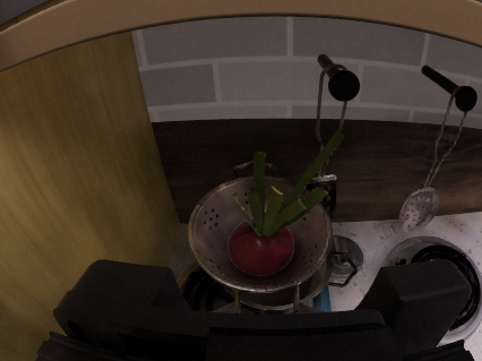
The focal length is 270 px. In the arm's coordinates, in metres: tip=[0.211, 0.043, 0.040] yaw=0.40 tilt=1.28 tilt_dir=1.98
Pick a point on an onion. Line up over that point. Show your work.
Onion: pixel (258, 237)
Spot straight below the gripper: (264, 338)
Error right in the image ≈ -0.004 m
Error up in the image ≈ 0.049 m
Image right, in the arm's axes = (cos(yaw), sin(yaw)) = (cos(0.40), sin(0.40)) = (0.921, 0.389)
Image up, in the arm's axes = (-sin(yaw), cos(yaw)) = (-0.389, 0.921)
Move = error right × image right + error up × image up = -0.004 × (0.921, 0.389) + 0.049 × (-0.389, 0.921) = (-0.023, 0.044) m
Goal = tip + move = (0.211, 0.043) + (-0.023, 0.044) = (0.188, 0.087) m
Distance to move = √((-0.023)² + 0.044²) = 0.050 m
Lined up already (within 0.02 m)? 0.050 ≥ 0.02, so no
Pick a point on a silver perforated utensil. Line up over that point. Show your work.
Silver perforated utensil: pixel (412, 225)
Spot straight below the gripper: (264, 338)
Error right in the image ≈ 0.137 m
Error up in the image ≈ 0.080 m
Image right, in the arm's axes = (cos(yaw), sin(yaw)) = (cos(0.40), sin(0.40)) = (0.921, 0.389)
Image up, in the arm's axes = (-sin(yaw), cos(yaw)) = (-0.389, 0.921)
Move = error right × image right + error up × image up = 0.137 × (0.921, 0.389) + 0.080 × (-0.389, 0.921) = (0.095, 0.127) m
Goal = tip + move = (0.211, 0.043) + (0.095, 0.127) = (0.306, 0.170) m
Distance to move = √(0.095² + 0.127²) = 0.159 m
Lined up already (within 0.02 m)? 0.159 ≥ 0.02, so no
